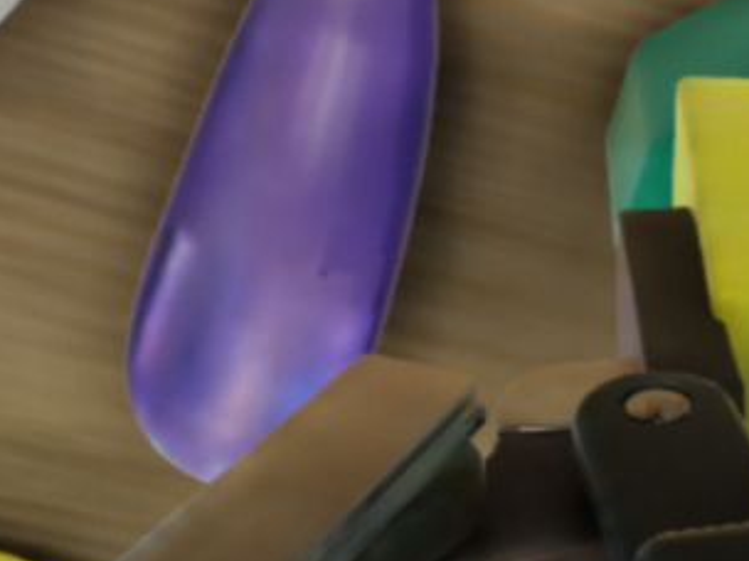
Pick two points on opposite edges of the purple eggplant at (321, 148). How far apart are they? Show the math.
True span ≈ 2.9 cm
Edge pixels: (202, 108), (420, 181)
Span in the image = √((420 − 202)² + (181 − 108)²) = 230 px
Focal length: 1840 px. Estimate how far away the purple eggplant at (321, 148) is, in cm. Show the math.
Depth = focal length × true span ÷ span in the image = 1840 × 2.9 ÷ 230 = 23.2 cm
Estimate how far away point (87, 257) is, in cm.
25.7
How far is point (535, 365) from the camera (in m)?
0.264
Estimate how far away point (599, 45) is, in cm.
25.0
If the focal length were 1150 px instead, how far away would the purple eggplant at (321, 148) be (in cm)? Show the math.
Depth = focal length × true span ÷ span in the image = 1150 × 2.9 ÷ 230 = 14.5 cm
